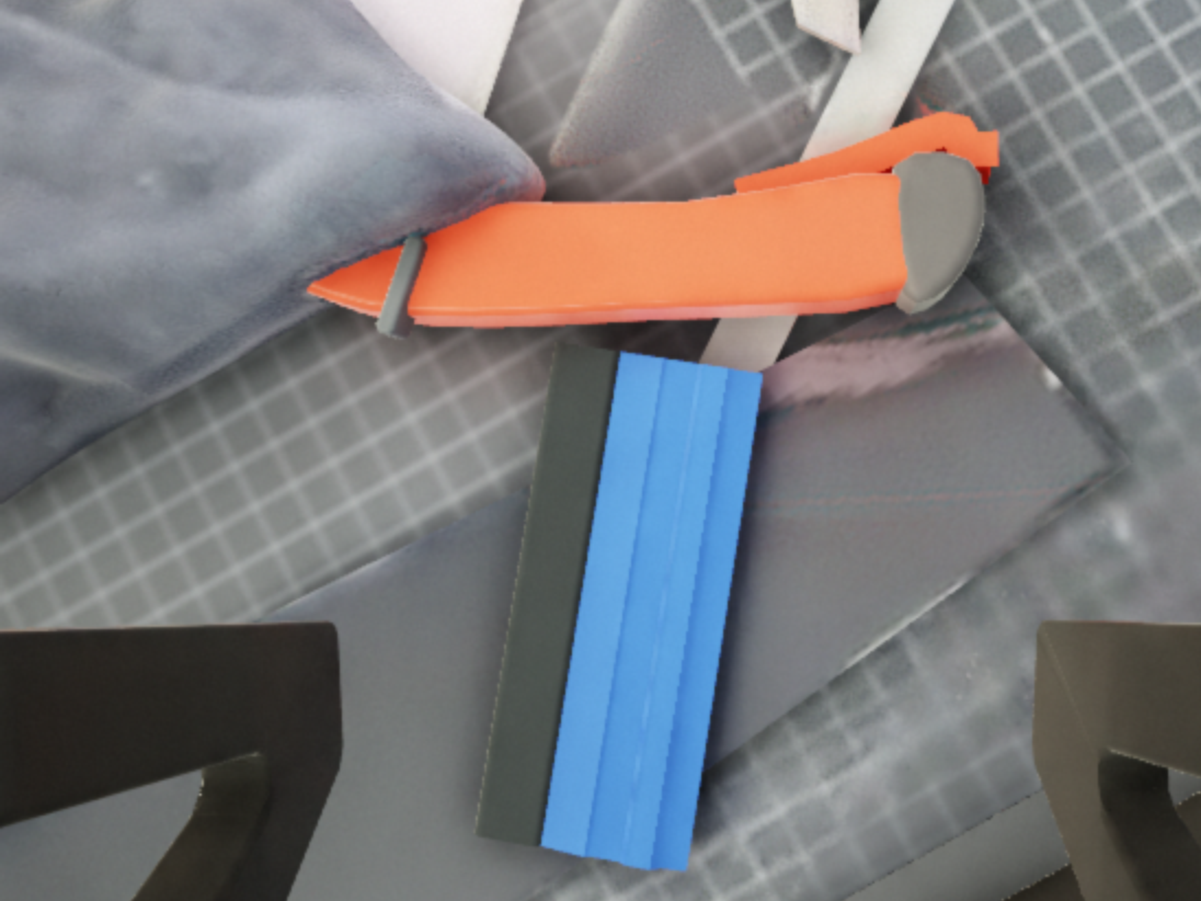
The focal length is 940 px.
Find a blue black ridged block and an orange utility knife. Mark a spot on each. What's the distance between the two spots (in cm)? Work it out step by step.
Blue black ridged block: pixel (656, 555), depth ≈ 18.5 cm
Orange utility knife: pixel (744, 255), depth ≈ 17.7 cm
Gap in the image plane ≈ 6.1 cm
Depth gap = 18.5 − 17.7 = 0.8 cm
Distance = √(gap in the image plane² + depth gap²) = √(6.1² + 0.8²) = 6.2 cm
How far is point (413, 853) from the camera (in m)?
0.189
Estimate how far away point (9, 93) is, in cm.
17.3
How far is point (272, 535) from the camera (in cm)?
20.1
